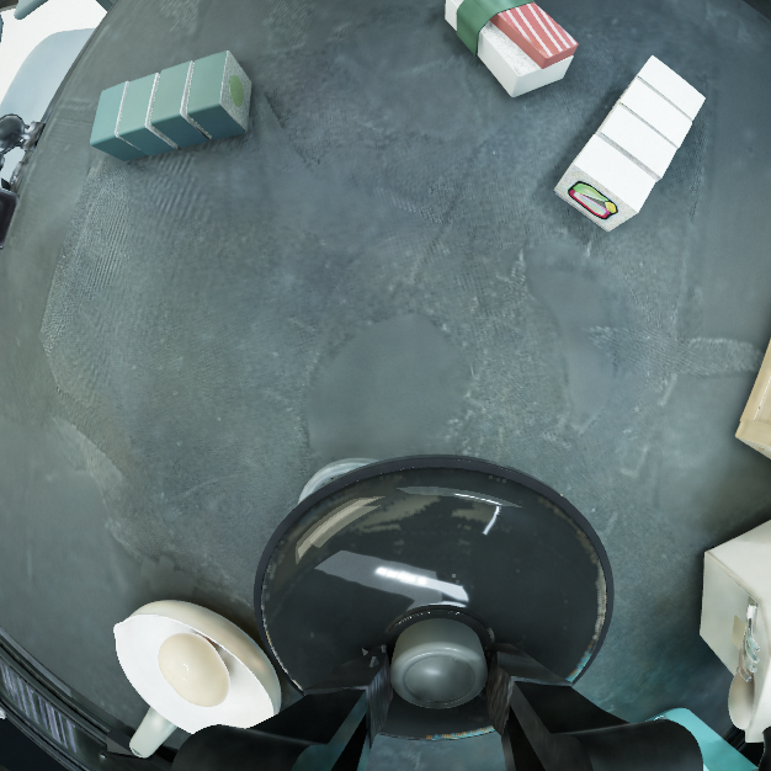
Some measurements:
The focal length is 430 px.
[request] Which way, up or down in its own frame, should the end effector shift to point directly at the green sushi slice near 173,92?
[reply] up
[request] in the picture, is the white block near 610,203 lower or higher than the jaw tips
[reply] higher
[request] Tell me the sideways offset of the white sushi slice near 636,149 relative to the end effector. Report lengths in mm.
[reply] right by 92 millimetres
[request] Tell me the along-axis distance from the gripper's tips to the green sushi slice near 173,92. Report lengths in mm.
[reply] 39 millimetres
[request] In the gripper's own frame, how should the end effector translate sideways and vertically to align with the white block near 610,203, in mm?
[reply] right by 80 millimetres and up by 170 millimetres
